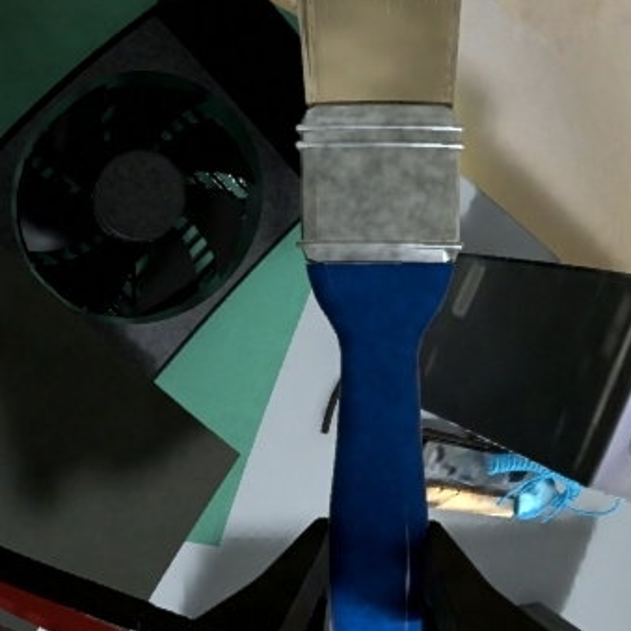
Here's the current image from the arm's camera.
[request] How much depth separates the point at (373, 563) from the point at (298, 157)?
Options: 0.181 metres | 0.272 metres | 0.410 metres
[reply] 0.181 metres
[request] Range to the point at (416, 380)?
Options: 0.094 metres | 0.248 metres | 0.152 metres
[reply] 0.094 metres
[request] Is the black computer component near (207, 38) in excess of 0.5 metres from the lens?
Options: No | Yes
[reply] No
[request] how far between the point at (317, 114) and the black computer component near (207, 38)
Options: 0.186 metres | 0.304 metres
[reply] 0.186 metres
